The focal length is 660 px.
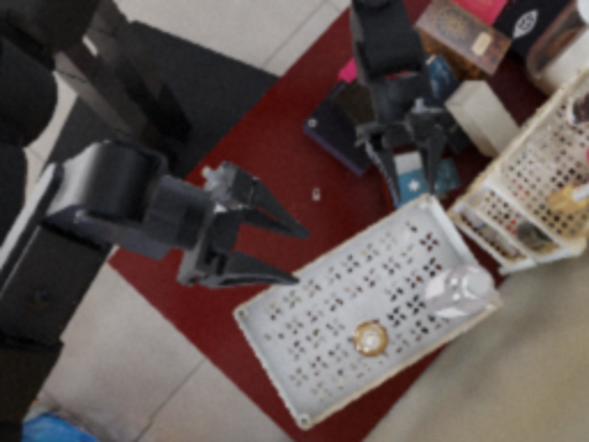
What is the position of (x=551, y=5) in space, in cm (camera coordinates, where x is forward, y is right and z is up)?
(130.9, 50.6, 42.5)

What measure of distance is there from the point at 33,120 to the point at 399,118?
16.18 inches

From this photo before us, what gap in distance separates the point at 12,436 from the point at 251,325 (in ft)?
1.410

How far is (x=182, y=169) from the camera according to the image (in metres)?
1.822

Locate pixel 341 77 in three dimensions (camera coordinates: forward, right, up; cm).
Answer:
(129.4, 9.2, 28.2)

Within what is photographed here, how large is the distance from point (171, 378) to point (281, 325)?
1.093m

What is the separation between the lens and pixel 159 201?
530 millimetres

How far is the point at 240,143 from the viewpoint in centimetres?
131.9

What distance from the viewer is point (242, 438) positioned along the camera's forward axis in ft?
6.395

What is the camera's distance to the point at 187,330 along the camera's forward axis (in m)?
1.266

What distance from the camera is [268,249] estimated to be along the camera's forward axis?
50.67 inches

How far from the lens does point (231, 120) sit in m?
1.840

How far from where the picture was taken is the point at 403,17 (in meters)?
0.758

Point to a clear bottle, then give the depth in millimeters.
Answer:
[442,298], 870 millimeters
